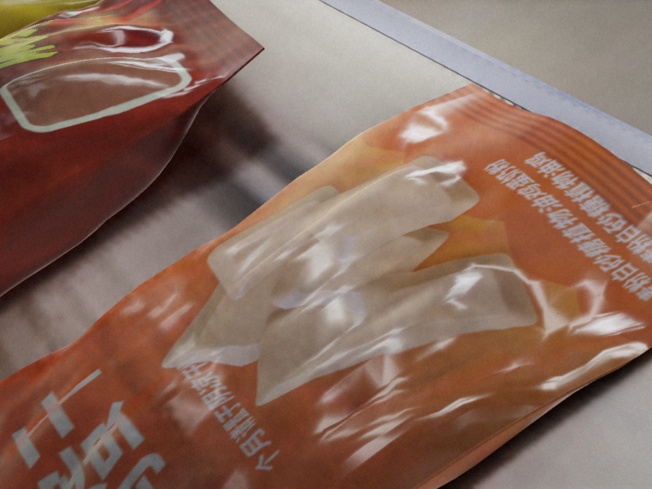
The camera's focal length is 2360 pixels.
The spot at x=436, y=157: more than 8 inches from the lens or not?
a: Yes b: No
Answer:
a
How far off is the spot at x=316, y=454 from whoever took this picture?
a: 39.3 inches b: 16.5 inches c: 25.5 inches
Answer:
b
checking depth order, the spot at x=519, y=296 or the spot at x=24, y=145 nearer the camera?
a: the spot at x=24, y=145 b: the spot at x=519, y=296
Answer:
b
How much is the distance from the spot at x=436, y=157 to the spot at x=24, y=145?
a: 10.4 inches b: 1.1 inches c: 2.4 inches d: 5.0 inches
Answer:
d
